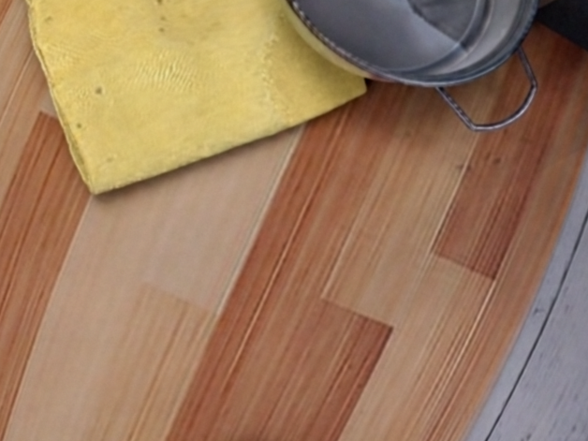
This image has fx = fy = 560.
From where this photo was taken, how far away is the spot at [286, 317]? Measure in centimeters. Answer: 20.0 cm
Estimate how far from the lens the spot at [154, 46] is. Measure in centimeters. Answer: 18.0 cm
Depth of the spot at [401, 432] from the viewer? Measure in centimeters. Answer: 20.7 cm
From where this photo was taken, how far away is the spot at [131, 289]? Measure in centimeters. Answer: 19.4 cm
What's the z-distance of the spot at [241, 195] from the camera? Measure in centimeters. Answer: 19.5 cm
What's the camera's distance to the spot at [42, 377]? Measure in centimeters. Answer: 19.4 cm
